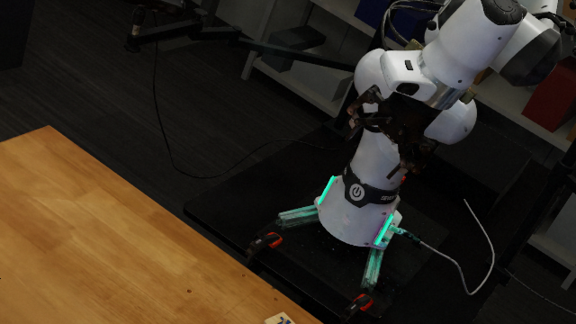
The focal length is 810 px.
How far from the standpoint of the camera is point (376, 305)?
1634 millimetres

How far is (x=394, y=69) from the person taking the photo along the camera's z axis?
3.805 feet

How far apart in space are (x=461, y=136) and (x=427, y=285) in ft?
1.304

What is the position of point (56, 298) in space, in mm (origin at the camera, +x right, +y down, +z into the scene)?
(-389, 229, 1368)

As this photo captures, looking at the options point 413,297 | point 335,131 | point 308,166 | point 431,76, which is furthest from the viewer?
point 335,131

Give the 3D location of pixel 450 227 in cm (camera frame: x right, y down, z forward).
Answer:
(40.2, 16.2, 201.6)

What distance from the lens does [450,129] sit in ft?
4.993

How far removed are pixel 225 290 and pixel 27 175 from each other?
1.494 feet

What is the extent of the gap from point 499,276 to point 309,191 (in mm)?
488

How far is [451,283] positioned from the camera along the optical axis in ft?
5.951

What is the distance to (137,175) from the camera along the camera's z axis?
3.094 meters

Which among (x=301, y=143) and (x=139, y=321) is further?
(x=301, y=143)

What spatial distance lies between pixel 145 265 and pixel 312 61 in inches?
29.93

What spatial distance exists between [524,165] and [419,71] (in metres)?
1.194

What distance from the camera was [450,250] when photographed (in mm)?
1927

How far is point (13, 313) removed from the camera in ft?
4.294

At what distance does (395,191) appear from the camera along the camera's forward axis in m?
1.659

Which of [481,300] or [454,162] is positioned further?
[454,162]

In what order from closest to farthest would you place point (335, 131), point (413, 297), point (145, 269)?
point (145, 269) → point (413, 297) → point (335, 131)

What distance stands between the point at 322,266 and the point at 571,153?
592mm

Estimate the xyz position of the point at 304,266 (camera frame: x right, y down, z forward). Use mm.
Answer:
(34, 213, 1655)

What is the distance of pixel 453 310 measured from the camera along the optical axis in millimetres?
1733

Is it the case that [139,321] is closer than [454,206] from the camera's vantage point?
Yes
